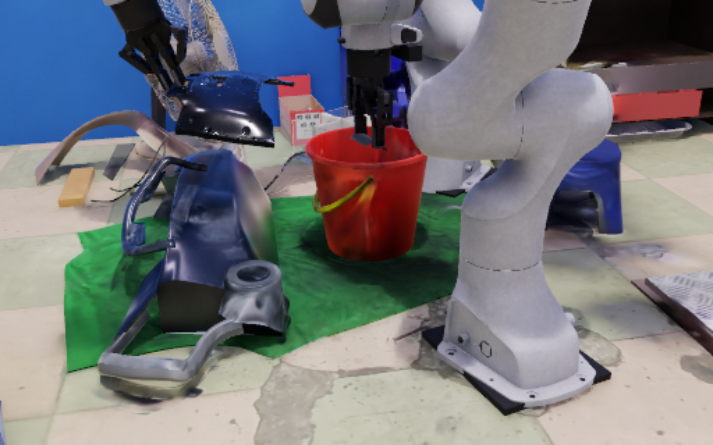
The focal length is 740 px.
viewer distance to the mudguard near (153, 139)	1.67 meters
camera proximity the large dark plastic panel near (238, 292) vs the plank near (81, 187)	the large dark plastic panel
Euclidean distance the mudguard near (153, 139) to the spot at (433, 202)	0.65 meters
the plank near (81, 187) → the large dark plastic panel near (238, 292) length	0.76 meters
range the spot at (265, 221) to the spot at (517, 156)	0.60 meters
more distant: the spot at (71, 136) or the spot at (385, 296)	the spot at (71, 136)
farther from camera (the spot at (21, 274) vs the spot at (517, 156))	the spot at (21, 274)
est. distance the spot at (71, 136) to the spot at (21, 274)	0.51 meters
